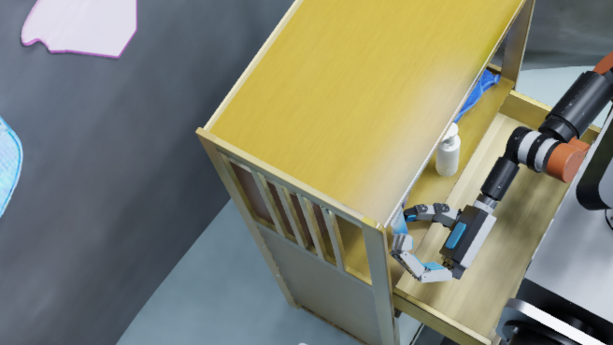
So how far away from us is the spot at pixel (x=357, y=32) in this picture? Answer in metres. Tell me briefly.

Roughly 1.51m.

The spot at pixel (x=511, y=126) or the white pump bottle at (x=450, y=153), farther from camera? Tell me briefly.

The spot at pixel (x=511, y=126) is further.

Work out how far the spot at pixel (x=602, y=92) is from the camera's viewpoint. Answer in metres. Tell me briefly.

That's 1.60m.

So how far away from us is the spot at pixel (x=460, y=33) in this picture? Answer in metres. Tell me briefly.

It's about 1.48m away.

